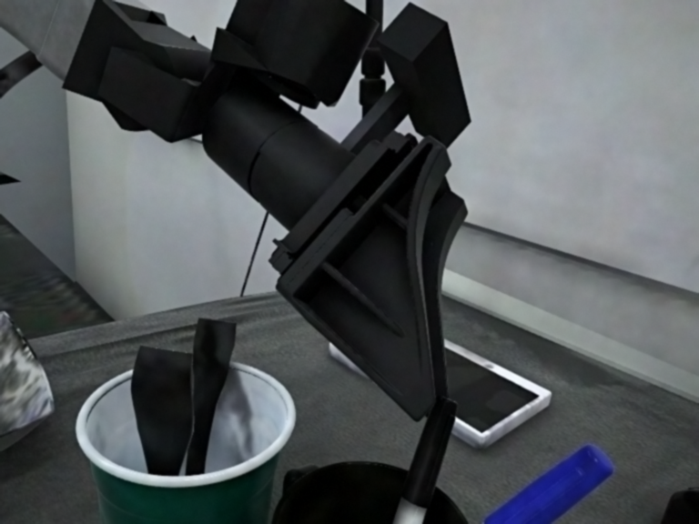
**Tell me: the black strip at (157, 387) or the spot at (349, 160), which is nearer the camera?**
The black strip at (157, 387)

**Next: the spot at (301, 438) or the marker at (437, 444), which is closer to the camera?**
The marker at (437, 444)

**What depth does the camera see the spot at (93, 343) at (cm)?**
Roughly 53.6 cm

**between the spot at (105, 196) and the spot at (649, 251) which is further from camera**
The spot at (105, 196)

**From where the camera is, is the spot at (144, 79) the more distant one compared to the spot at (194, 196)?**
No

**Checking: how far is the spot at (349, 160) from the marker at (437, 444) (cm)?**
Roughly 14.6 cm

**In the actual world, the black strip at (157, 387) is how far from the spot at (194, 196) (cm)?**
Roughly 120.2 cm

